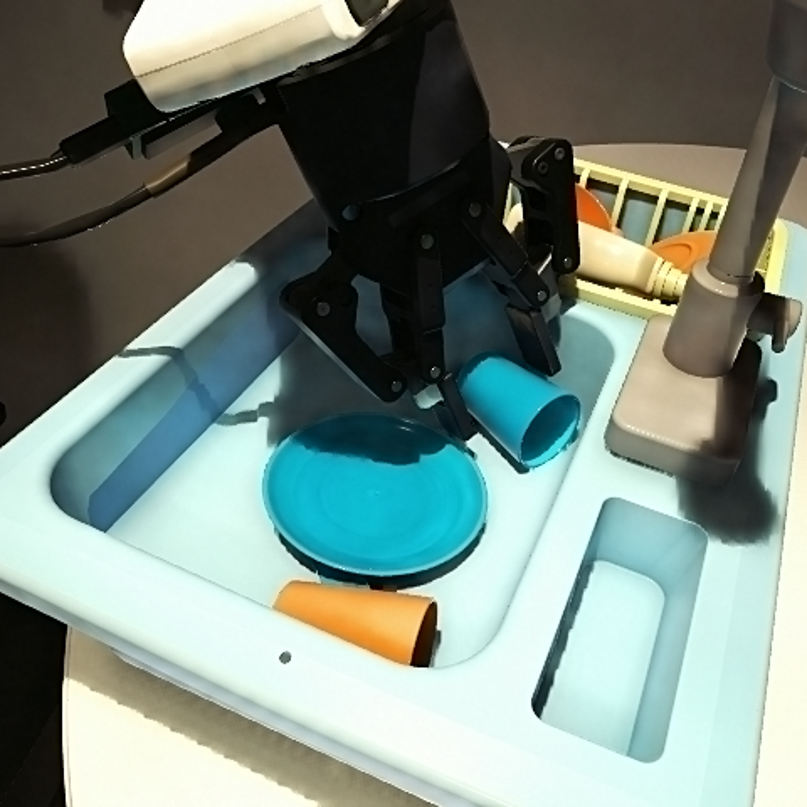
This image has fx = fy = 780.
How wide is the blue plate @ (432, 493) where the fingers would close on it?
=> 9.9 cm
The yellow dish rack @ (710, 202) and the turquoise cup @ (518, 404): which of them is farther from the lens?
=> the yellow dish rack
